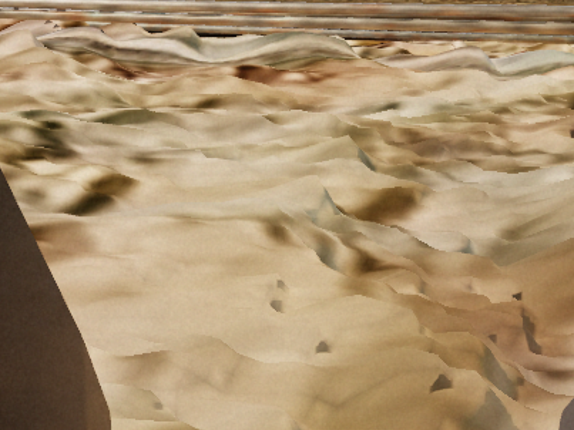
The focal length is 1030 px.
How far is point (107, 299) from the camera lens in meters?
0.261

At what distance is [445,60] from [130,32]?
0.254m

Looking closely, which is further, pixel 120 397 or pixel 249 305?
pixel 249 305

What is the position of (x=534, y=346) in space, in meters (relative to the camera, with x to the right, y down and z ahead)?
(0.070, 0.037, 0.294)

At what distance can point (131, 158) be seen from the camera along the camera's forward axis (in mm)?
442

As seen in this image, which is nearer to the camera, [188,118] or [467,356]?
[467,356]

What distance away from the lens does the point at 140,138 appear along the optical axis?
18.40 inches

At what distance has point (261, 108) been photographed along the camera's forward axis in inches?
23.64

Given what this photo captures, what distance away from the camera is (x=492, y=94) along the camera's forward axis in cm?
63.3

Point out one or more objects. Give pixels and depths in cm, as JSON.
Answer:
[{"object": "long rebar rod", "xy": [168, 6], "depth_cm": 75.7}]

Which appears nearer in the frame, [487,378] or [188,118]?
[487,378]

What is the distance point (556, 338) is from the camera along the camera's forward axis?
29.9 centimetres

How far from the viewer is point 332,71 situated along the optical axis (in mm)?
696

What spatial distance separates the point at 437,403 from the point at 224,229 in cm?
11.2

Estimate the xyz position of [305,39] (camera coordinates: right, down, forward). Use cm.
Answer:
(1.4, -13.1, 76.9)

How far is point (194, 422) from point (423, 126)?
35.6 centimetres

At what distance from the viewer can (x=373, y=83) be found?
659 millimetres

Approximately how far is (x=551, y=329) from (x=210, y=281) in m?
0.104
